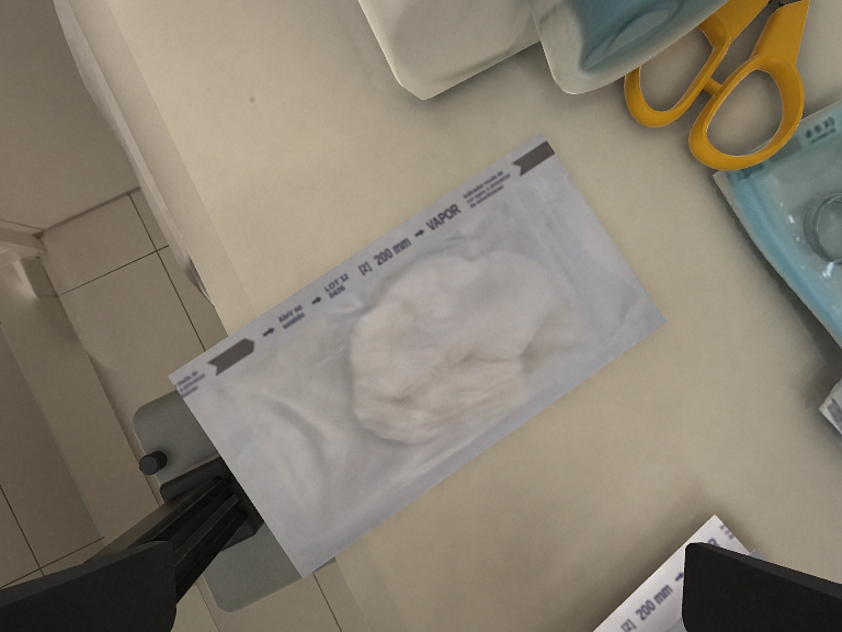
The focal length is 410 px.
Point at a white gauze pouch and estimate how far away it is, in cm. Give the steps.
Location: (535, 272)
Opposite edges: (235, 477), (606, 230)
Span in pixels = √((606 - 235)² + (477 - 230)²) = 446 px
True span ≈ 18.0 cm
Depth = focal length · true span / span in pixels = 410 · 18.0 / 446 = 16.5 cm
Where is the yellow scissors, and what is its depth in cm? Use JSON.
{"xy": [784, 27], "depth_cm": 16.3}
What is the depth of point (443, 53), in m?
0.139
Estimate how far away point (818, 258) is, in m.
0.168
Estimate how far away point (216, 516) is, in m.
0.658
